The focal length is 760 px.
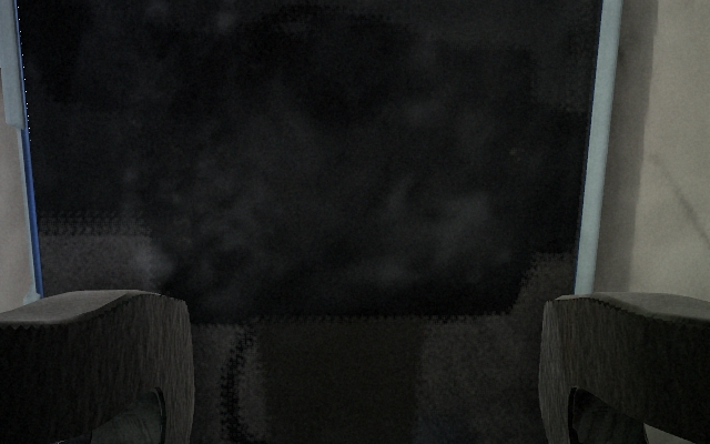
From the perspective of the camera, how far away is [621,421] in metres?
0.07

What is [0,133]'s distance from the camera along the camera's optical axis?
0.10 metres

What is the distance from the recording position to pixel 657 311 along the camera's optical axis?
5.5 centimetres

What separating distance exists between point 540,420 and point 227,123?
0.06 meters

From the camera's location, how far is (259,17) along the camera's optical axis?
0.294 ft

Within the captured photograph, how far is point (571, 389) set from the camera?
0.232 feet

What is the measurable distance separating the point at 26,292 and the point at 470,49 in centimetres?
7.2

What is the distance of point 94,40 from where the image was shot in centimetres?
9.0

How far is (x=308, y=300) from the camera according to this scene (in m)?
0.10

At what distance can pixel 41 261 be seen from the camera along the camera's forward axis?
0.10 meters

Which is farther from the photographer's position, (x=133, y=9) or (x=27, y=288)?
(x=27, y=288)

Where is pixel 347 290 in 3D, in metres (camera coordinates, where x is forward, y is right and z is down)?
(0.099, -0.001, 0.009)

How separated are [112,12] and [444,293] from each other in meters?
0.05

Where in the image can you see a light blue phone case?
(604, 99)

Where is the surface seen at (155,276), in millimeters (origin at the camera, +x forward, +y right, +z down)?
(98, -26, 7)

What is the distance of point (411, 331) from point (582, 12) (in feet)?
0.15

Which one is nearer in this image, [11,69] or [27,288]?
[11,69]
